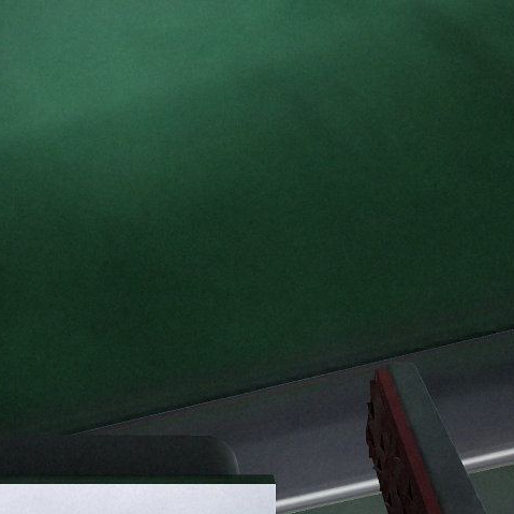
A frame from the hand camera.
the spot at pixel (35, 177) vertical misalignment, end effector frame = 0.9 inches down
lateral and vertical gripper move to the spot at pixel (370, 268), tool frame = 2.9 inches to the right, 1.6 inches down
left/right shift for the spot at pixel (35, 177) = 1.9 inches to the left
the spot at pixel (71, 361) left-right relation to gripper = left
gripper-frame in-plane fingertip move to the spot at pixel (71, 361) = 1.3 inches to the left, 3.0 inches down
